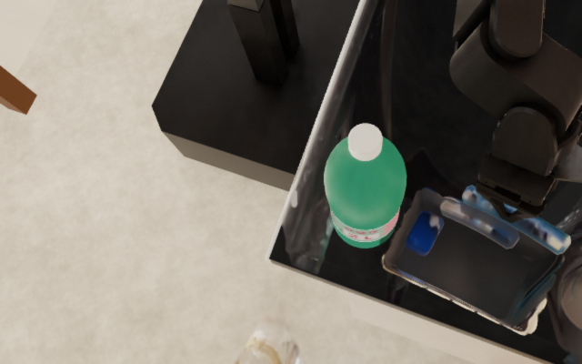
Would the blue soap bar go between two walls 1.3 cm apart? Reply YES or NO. NO
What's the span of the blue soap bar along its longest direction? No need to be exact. around 6 cm
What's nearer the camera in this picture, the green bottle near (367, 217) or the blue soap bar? the green bottle
